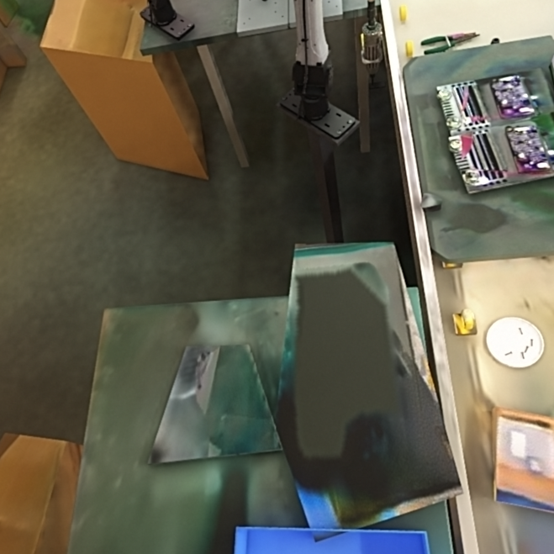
the flat trapezoidal panel at x=225, y=401 / the white round lid at x=504, y=337 distance ... 56.1cm
the point at x=492, y=129 / the point at x=315, y=261 distance ... 50.5cm
the point at x=260, y=490 / the point at x=85, y=364 distance ... 122.3cm
the point at x=80, y=329 / the point at x=64, y=277 distance ... 26.5cm
the point at x=260, y=490 camera distance ... 95.5cm
camera range to the flat trapezoidal panel at x=225, y=401 ... 102.1cm
distance camera to the white round lid at x=504, y=337 ... 106.3cm
